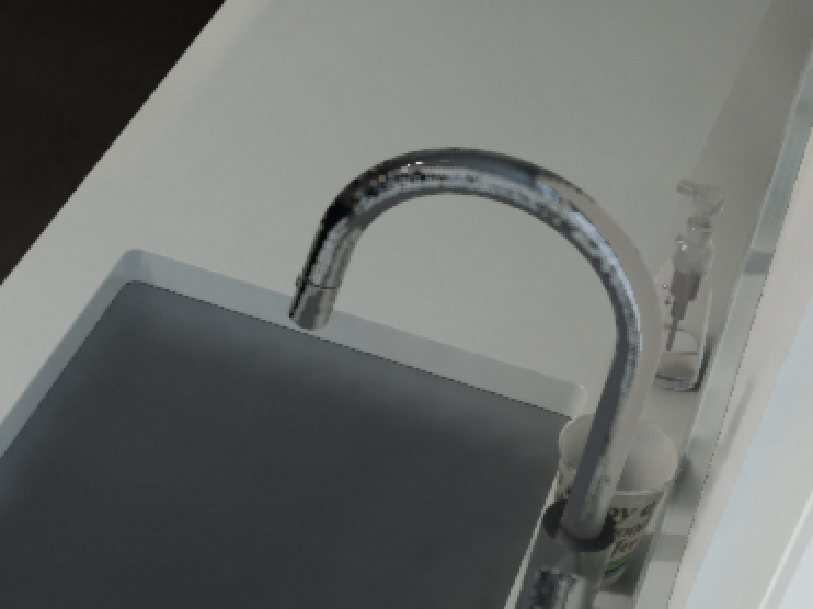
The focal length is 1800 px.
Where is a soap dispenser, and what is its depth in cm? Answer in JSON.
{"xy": [682, 307], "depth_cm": 147.2}
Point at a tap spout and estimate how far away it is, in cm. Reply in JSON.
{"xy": [329, 250], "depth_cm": 115.9}
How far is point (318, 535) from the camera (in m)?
1.43
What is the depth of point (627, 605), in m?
1.35
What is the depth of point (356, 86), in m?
1.80
